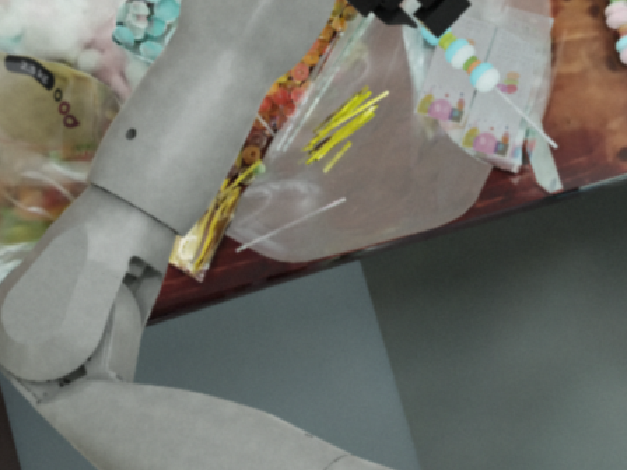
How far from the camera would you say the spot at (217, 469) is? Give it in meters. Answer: 1.88 m
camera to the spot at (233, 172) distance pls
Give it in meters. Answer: 2.30 m
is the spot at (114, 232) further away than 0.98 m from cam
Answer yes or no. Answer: Yes
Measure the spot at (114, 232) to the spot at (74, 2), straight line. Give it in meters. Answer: 0.36 m
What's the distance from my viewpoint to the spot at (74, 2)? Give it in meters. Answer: 2.27 m
